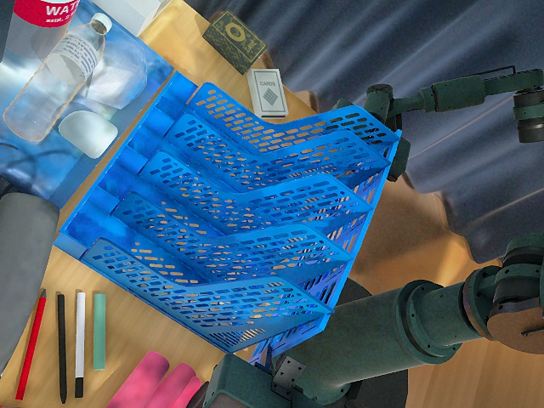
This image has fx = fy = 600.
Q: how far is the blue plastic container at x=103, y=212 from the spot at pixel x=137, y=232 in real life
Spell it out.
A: fifty-six millimetres
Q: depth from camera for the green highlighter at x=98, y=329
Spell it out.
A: eight hundred one millimetres
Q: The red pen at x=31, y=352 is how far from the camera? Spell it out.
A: seven hundred fifty-two millimetres
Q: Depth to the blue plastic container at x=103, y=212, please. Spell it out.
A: eight hundred sixty-eight millimetres
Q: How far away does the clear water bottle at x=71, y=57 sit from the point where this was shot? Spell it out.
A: eight hundred forty-five millimetres
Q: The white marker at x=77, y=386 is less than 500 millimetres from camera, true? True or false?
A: false
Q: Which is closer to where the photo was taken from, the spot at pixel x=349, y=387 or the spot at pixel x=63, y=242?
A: the spot at pixel x=63, y=242
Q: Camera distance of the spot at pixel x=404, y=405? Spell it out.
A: one thousand five hundred forty millimetres
